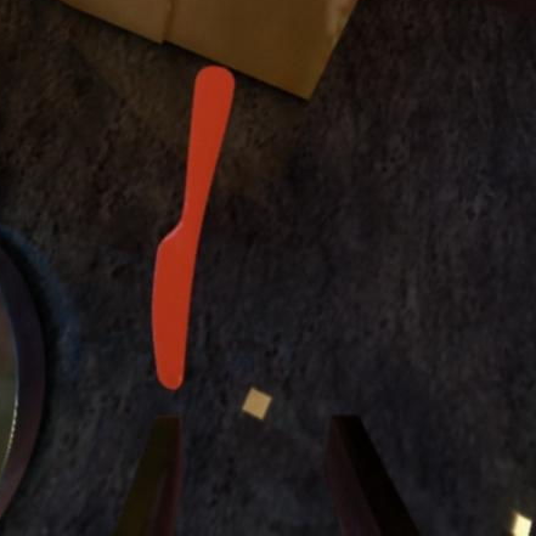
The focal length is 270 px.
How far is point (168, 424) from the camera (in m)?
0.070
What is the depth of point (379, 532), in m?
0.049
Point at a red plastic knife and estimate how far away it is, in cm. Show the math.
Position in the image: (176, 302)
Edges: (159, 377), (214, 65)
Size in the image = √((214 - 159)² + (377 - 65)²) = 317 px
Physical size ≈ 16.9 cm
Depth = focal length × physical size / size in the image = 270 × 16.9 / 317 = 14.4 cm
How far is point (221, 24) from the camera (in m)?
0.131
